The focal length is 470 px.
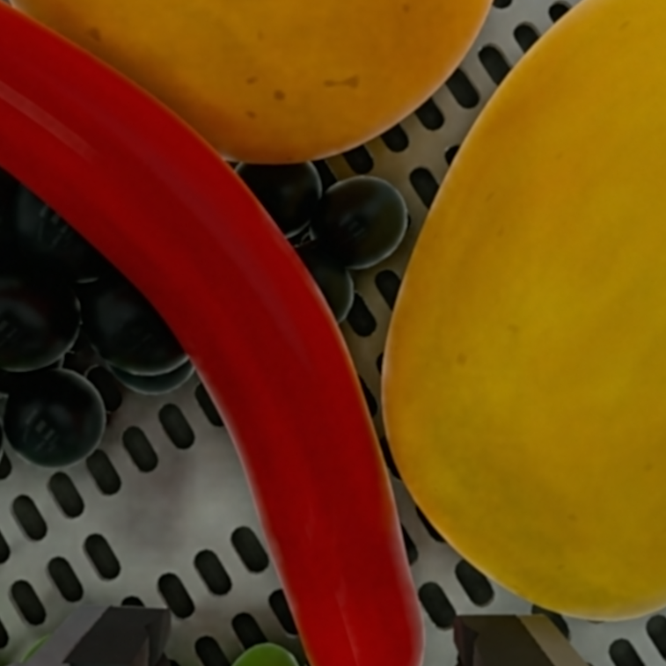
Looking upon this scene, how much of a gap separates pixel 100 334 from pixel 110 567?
0.225 ft

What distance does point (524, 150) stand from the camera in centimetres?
6.3

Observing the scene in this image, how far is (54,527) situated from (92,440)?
26 mm

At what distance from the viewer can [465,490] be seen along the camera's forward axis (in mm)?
63

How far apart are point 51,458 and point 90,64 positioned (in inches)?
2.79

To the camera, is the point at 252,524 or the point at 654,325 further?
the point at 252,524

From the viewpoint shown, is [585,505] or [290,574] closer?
[585,505]

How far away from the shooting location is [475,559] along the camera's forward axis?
69mm

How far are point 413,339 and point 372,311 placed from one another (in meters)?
0.035

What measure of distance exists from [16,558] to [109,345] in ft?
0.216

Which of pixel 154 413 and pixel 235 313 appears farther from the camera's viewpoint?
pixel 154 413

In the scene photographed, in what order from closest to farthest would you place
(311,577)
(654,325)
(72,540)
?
1. (654,325)
2. (311,577)
3. (72,540)

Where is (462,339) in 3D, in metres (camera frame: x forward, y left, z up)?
(0.063, -0.017, -0.001)

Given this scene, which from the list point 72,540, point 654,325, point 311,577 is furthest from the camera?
point 72,540

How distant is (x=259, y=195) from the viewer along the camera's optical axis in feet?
0.289

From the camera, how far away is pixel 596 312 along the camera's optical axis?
0.179ft

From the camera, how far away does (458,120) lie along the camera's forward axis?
0.107 metres

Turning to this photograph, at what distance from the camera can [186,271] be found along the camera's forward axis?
0.199 feet

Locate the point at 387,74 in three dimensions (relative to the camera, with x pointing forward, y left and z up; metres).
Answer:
(0.067, -0.008, 0.037)

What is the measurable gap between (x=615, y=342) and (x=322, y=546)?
50 millimetres

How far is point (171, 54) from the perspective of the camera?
0.057 metres

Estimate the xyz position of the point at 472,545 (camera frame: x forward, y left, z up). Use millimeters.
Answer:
(66, -19, -30)

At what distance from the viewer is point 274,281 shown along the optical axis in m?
0.065
